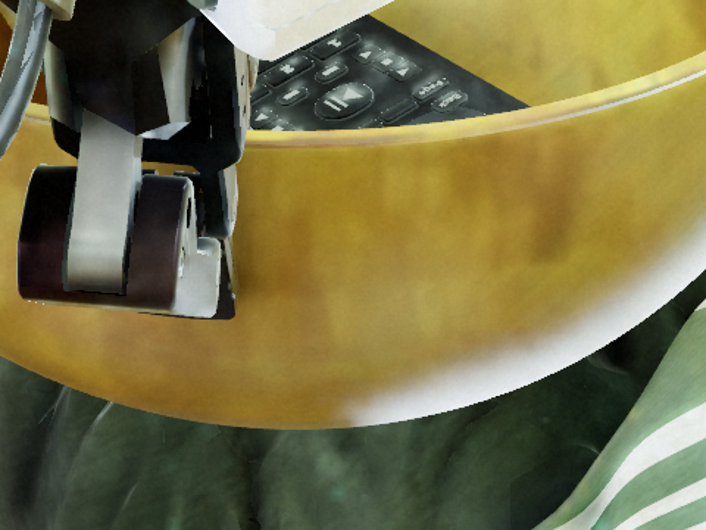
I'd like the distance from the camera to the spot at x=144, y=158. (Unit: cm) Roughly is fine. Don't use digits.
Fifty-six centimetres.
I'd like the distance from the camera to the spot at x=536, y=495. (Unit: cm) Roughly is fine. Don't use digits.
Ninety-four centimetres.
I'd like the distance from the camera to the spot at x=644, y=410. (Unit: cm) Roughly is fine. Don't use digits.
Ninety-three centimetres.
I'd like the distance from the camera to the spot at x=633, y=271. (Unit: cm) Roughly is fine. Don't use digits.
Sixty-five centimetres.
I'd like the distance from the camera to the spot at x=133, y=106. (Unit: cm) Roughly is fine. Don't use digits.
Fifty-one centimetres.
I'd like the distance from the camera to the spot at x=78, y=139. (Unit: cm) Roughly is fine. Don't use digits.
Fifty-five centimetres.
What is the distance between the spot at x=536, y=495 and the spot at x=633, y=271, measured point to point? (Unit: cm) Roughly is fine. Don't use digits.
Thirty centimetres.
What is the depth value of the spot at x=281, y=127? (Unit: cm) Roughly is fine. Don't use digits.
Seventy-seven centimetres.
